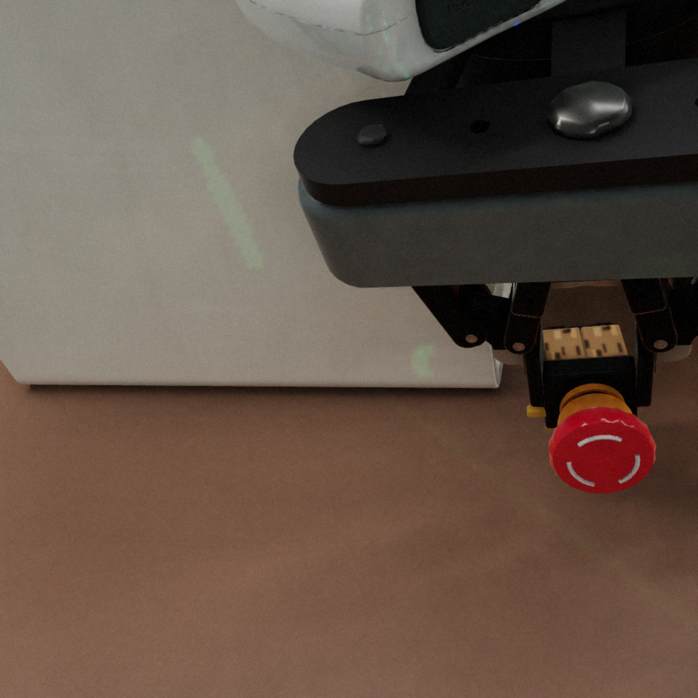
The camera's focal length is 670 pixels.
the spot at pixel column 586, row 22 depth value (m) = 0.15
the spot at pixel column 633, row 200 camera depth (m) = 0.12
the spot at pixel column 591, row 566 depth (m) = 0.29
the spot at pixel column 349, row 671 distance from lens (m) = 0.28
greater camera distance (the spot at pixel column 66, row 584, the spot at pixel column 556, row 223) = spot at pixel column 66, row 584
the spot at pixel column 36, row 332 depth from viewpoint (m) = 0.46
line length the spot at pixel column 349, row 671 to the spot at pixel column 586, row 22 (m) = 0.25
